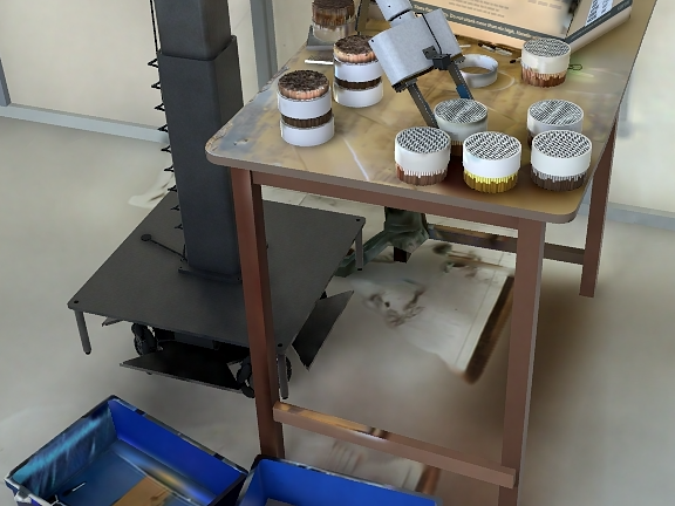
From the lens, the spot at pixel (356, 144) is about 1.93 m away.
The estimated depth of the spot at pixel (121, 440) from the camera is 2.56 m.
The Euclidean distance from the spot at pixel (500, 239) to the spot at pixel (523, 38) measures 0.91 m.
